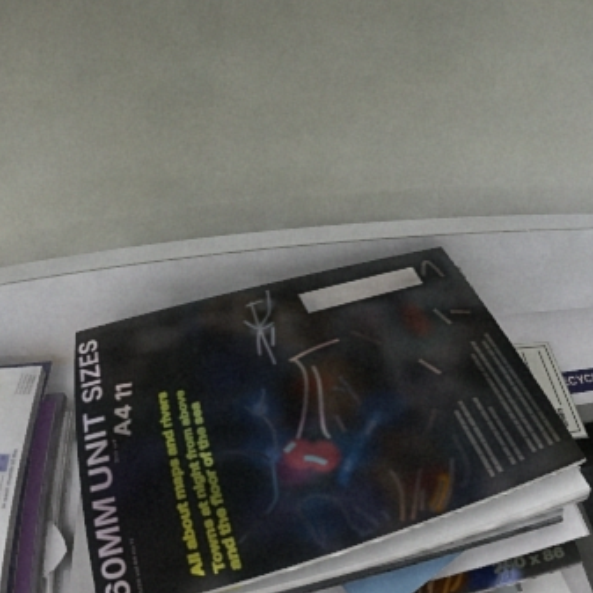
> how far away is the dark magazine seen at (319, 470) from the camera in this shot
309 millimeters
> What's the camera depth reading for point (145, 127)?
405 millimeters
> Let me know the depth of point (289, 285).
429 millimeters
